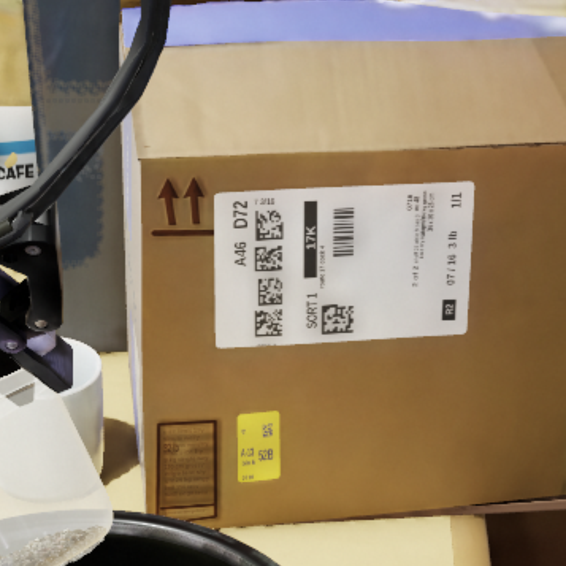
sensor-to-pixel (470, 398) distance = 113 cm
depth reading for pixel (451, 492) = 117 cm
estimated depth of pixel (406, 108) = 106 cm
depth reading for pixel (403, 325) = 110 cm
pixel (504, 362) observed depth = 112 cm
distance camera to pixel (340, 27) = 107 cm
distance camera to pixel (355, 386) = 112 cm
